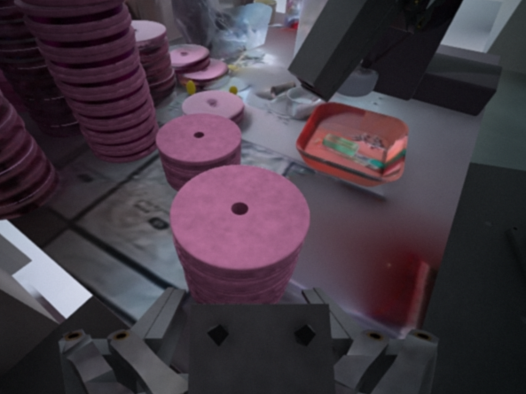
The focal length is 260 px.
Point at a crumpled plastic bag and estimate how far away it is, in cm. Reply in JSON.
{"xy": [214, 25], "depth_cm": 48.1}
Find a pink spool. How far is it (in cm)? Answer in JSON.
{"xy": [24, 166], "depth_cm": 24.4}
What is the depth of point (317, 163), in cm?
29.0
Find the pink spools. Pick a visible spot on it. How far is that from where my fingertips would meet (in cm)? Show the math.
Where the fingertips would meet: pixel (243, 297), depth ≈ 18.1 cm
Pink spools: pixel (121, 110), depth ≈ 26.8 cm
Ahead = object depth − fingertip depth = 26.8 − 18.1 = 8.7 cm
Right of the fingertips ≈ -12.4 cm
Down from the fingertips ≈ -17.2 cm
Straight-line distance = √(ahead² + right² + down²) = √(8.7² + (-12.4)² + (-17.2)²) = 22.9 cm
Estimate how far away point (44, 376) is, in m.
0.707
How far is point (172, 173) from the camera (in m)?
0.273
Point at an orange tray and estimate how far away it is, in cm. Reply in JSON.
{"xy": [370, 127], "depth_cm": 34.7}
